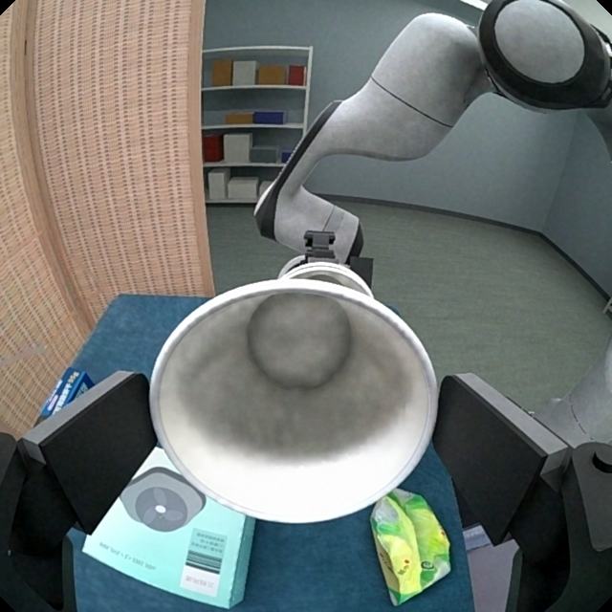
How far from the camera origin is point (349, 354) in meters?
0.14

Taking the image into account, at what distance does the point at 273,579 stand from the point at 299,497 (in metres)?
0.32

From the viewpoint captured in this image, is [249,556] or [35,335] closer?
[249,556]

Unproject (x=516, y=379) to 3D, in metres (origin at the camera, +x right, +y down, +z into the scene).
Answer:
(1.298, 0.450, 1.425)

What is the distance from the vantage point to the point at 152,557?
18.2cm

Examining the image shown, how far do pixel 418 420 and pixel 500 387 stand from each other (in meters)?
1.76

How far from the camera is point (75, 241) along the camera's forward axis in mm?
655

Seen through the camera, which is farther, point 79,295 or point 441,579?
point 79,295

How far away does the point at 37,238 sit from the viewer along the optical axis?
0.56 meters

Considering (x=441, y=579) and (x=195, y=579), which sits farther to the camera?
(x=441, y=579)

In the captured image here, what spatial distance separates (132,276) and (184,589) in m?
0.83

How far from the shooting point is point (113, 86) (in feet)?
1.45

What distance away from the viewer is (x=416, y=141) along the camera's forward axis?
25.8 cm

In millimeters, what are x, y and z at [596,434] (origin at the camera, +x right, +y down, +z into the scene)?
(387, 172, 220)

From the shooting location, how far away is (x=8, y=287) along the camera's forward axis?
1.552ft

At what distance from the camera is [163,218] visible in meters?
0.70

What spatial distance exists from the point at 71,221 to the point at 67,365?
47.5 cm

